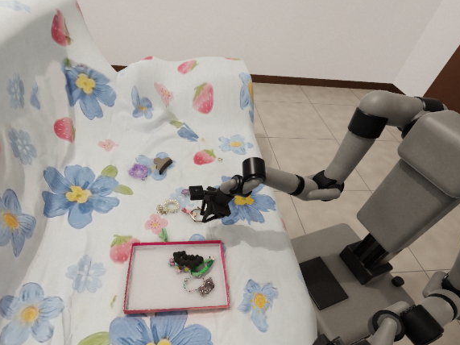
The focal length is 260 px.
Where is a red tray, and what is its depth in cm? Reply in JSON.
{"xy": [152, 264], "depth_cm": 83.1}
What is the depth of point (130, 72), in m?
1.249
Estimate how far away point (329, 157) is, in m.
2.046
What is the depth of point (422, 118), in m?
0.642
